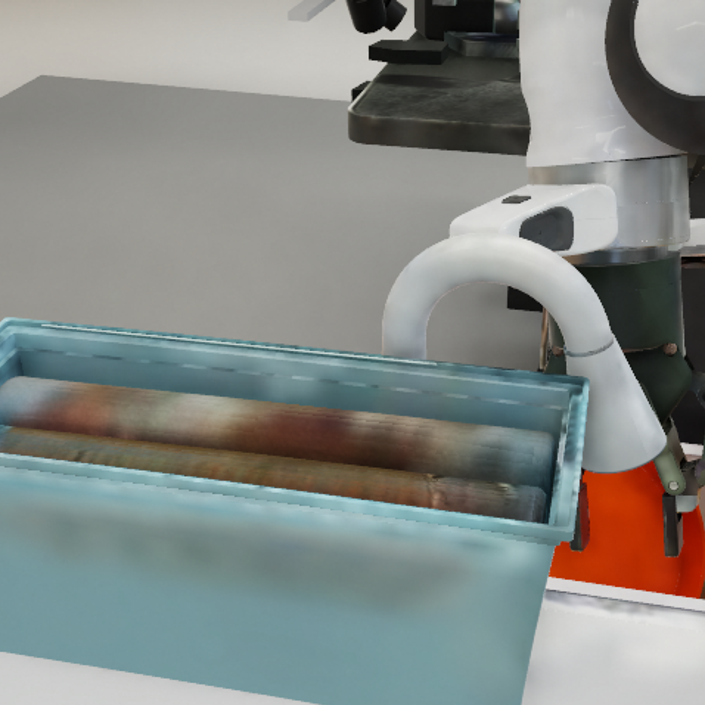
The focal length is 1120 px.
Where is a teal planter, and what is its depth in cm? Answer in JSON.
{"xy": [345, 462], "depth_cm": 44.3}
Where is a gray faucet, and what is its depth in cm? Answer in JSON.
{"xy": [528, 264], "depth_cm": 44.4}
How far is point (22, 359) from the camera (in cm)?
50.3
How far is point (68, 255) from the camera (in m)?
2.25
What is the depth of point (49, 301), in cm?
208.2
